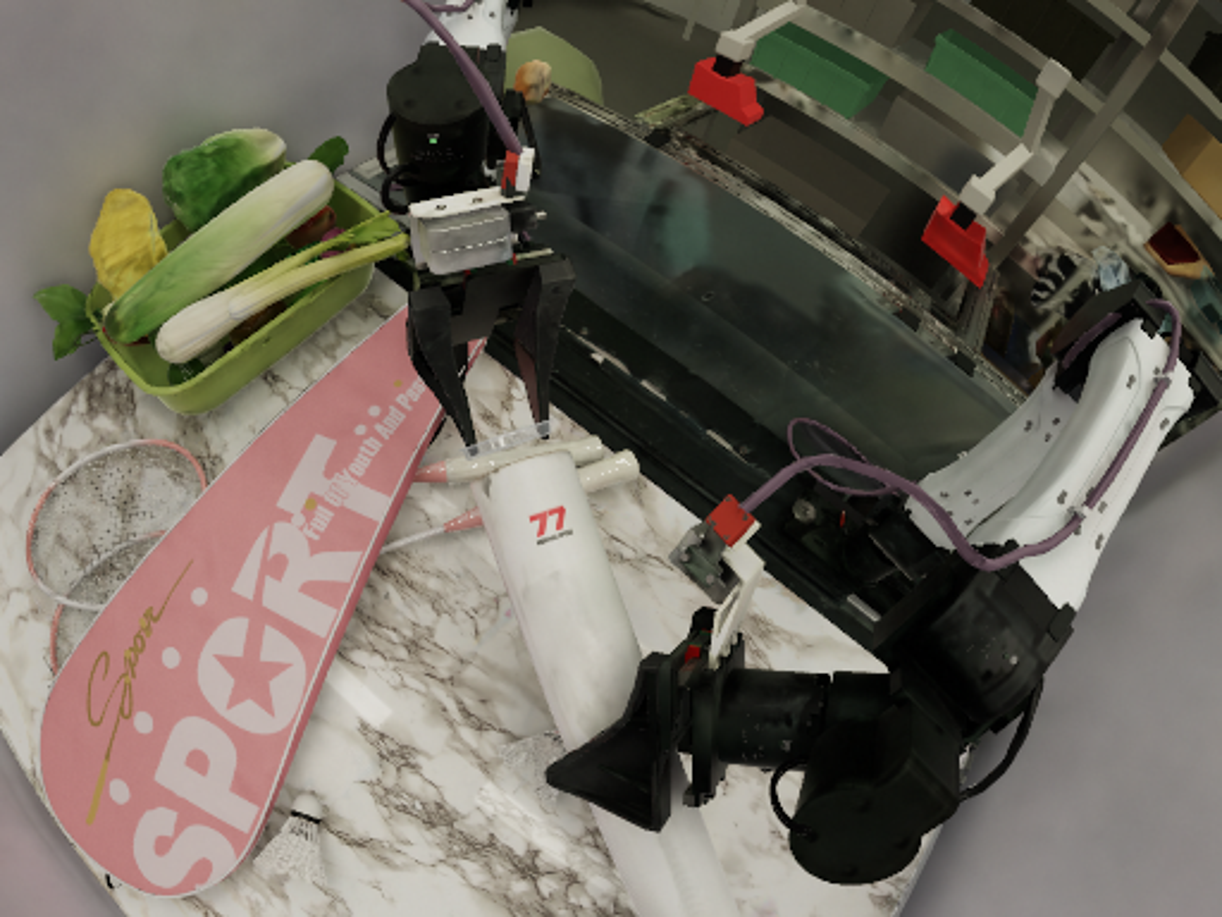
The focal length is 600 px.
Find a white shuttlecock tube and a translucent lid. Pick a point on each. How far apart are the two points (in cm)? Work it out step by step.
White shuttlecock tube: at (569, 591), depth: about 32.8 cm
Translucent lid: at (485, 445), depth: about 36.5 cm
Offset across the image: about 9.9 cm
Depth offset = 36.5 - 32.8 = 3.7 cm
Distance = sqrt(offset across the image^2 + depth offset^2) = sqrt(9.9^2 + 3.7^2) = 10.6 cm
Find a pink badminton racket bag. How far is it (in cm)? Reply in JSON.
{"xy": [232, 653], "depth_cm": 41.9}
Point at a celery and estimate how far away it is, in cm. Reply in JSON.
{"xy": [194, 318], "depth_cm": 48.9}
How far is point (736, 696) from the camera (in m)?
0.30
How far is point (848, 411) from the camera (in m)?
0.76
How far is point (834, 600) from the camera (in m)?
0.63
